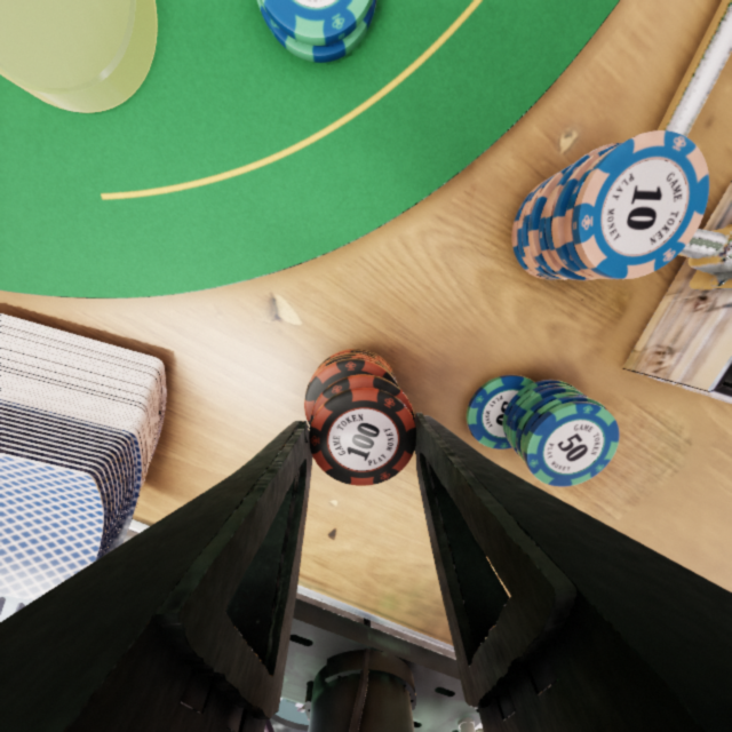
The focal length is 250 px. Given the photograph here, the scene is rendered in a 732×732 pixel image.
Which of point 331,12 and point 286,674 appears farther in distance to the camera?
point 286,674

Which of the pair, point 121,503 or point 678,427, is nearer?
point 121,503

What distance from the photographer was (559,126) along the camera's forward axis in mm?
97

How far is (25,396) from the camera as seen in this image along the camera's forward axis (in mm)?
94

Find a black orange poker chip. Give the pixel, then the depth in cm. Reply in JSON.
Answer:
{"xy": [358, 439], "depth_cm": 9.2}

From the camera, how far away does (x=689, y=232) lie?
0.078 meters

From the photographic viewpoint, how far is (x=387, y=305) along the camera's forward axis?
0.112m

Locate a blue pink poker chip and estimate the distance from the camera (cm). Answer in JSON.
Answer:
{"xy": [627, 222], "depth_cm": 7.6}

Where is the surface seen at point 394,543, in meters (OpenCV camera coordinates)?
(0.017, 0.105, 0.149)

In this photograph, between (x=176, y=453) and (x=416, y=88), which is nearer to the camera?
(x=416, y=88)

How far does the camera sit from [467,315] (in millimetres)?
114

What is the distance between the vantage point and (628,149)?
0.071m

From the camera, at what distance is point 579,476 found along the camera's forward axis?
0.109 m

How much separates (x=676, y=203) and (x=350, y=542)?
0.197 meters

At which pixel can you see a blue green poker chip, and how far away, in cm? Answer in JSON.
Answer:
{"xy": [490, 434], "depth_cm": 12.6}

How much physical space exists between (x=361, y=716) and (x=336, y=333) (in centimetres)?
20.3

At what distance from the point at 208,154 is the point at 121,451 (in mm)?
115

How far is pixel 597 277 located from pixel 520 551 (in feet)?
0.310

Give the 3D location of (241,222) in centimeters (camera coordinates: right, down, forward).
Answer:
(-4.9, -5.6, 9.9)

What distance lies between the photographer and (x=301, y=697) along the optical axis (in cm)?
16.7
